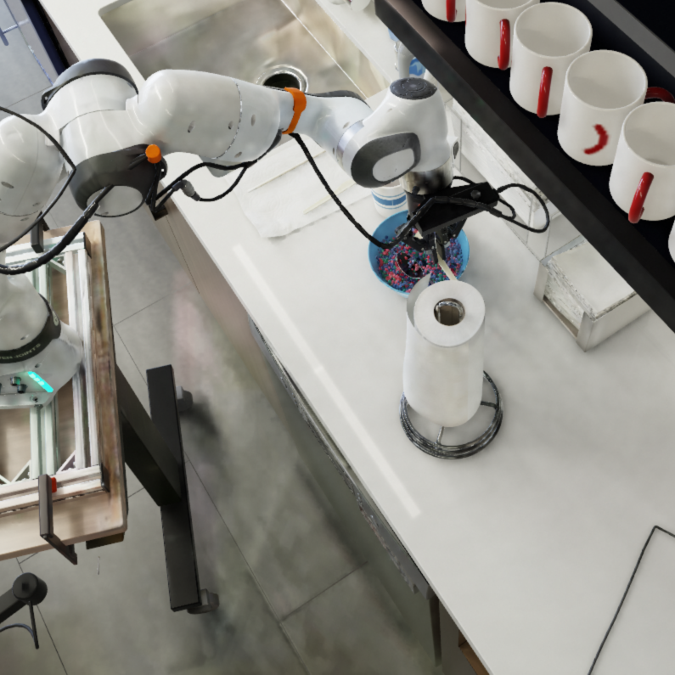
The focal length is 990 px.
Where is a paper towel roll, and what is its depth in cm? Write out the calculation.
Location: (447, 344)
Opposite edges: (406, 348), (483, 351)
Size in the image = √((483 - 406)² + (351 - 348)²) = 77 px
True size ≈ 11.3 cm
Depth = focal length × true size / size in the image = 990 × 11.3 / 77 = 145.3 cm
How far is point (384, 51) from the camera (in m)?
2.05
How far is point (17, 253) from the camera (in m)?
1.86
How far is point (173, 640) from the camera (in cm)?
227.3
